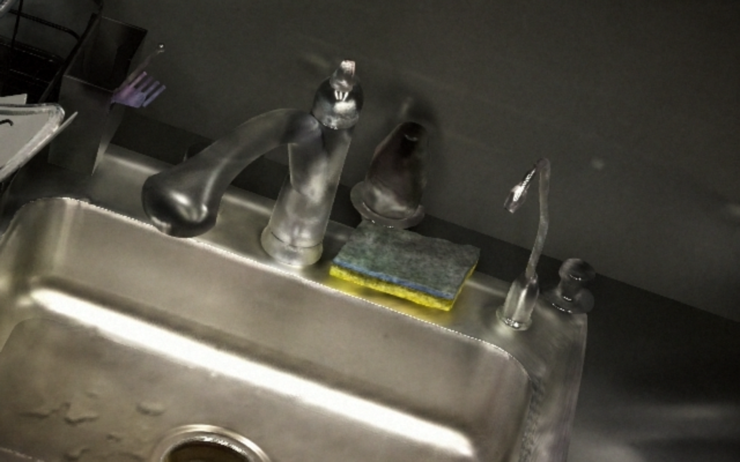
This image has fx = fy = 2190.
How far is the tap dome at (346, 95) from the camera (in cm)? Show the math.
Physical size ≈ 4.0 cm
Endpoints: (319, 86), (364, 101)
Size in pixels = √((364 − 319)² + (101 − 86)²) = 47 px
Distance = focal length × physical size ÷ size in pixels = 2190 × 4.0 ÷ 47 = 186.4 cm
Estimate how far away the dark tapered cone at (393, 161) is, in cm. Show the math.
Physical size ≈ 9.7 cm
Endpoints: (384, 226), (399, 124)
Size in pixels = √((399 − 384)² + (226 − 124)²) = 103 px
Distance = focal length × physical size ÷ size in pixels = 2190 × 9.7 ÷ 103 = 206.2 cm
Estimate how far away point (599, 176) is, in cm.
202.8
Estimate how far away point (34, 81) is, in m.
2.040
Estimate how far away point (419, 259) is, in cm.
198.5
